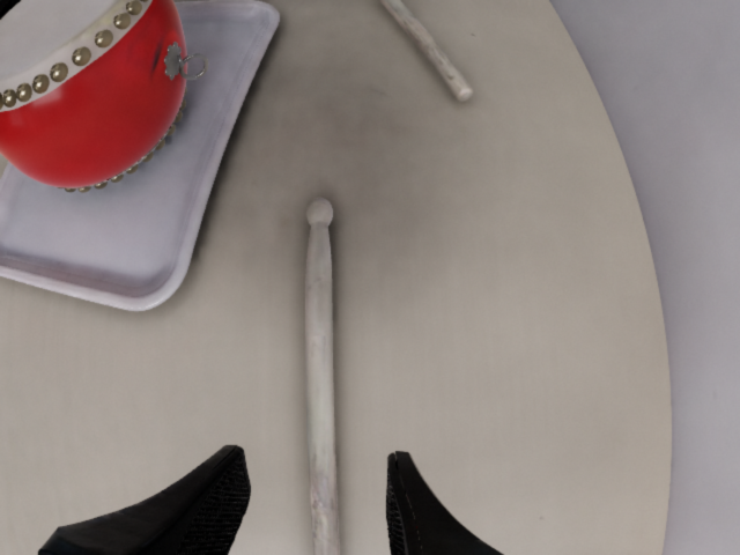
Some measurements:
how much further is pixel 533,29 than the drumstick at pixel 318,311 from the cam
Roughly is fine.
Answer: 0.11 metres
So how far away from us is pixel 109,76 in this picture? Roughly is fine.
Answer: 0.13 metres
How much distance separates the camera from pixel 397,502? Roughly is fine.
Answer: 0.08 metres
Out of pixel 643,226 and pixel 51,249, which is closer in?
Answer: Pixel 51,249
